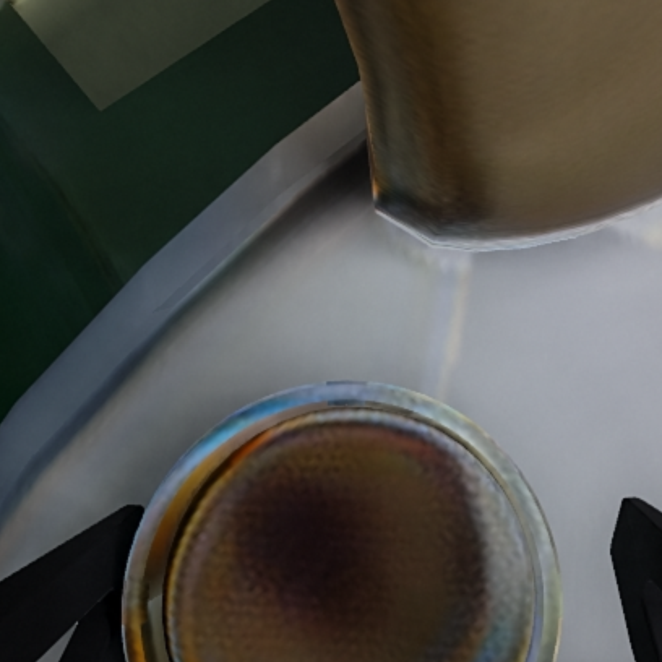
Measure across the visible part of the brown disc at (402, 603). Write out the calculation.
Actual size ~ 5.8 cm
Edges: (162, 603), (535, 603)
Apparent size = 535 - 162 = 373 px
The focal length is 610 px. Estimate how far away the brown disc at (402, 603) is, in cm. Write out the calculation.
Distance from the camera = focal length * actual size / apparent size = 610 * 5.8 / 373 = 9.5 cm
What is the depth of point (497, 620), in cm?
9.6
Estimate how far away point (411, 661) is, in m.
0.095
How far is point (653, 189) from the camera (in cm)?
12.1
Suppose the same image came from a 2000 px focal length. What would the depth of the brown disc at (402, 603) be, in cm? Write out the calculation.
Distance from the camera = focal length * actual size / apparent size = 2000 * 5.8 / 373 = 31.1 cm
